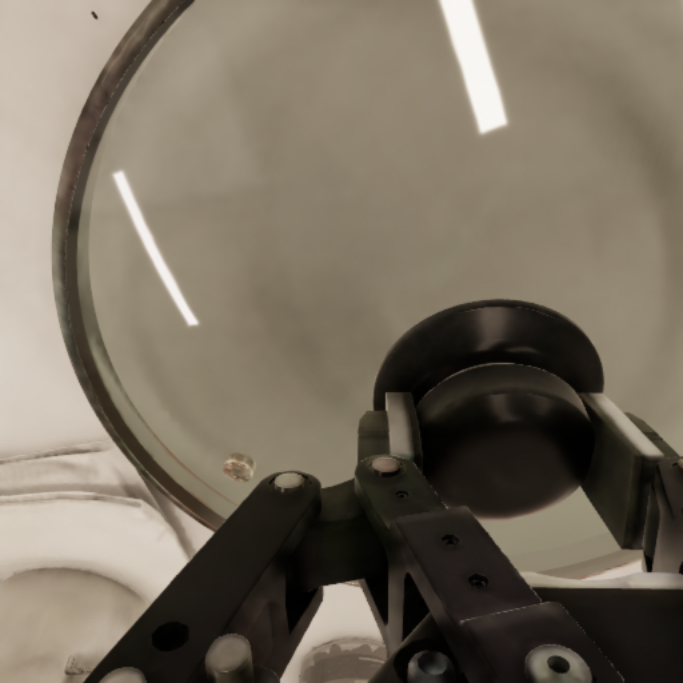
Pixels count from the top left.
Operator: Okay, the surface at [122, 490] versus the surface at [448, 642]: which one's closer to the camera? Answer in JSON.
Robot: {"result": "surface at [448, 642]"}
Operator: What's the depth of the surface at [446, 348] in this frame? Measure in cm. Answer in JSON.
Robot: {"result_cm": 15.6}
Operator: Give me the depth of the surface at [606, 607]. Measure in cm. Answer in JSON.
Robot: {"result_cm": 8.6}
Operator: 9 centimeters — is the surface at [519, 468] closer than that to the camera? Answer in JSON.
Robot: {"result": false}
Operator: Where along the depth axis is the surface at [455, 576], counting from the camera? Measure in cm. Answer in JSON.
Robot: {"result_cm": 8.3}
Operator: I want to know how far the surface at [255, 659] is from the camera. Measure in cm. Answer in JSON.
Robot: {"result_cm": 9.4}
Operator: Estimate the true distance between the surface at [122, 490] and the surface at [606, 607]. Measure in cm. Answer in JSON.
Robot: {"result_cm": 24.5}
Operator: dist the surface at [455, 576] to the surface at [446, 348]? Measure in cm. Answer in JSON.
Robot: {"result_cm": 7.9}
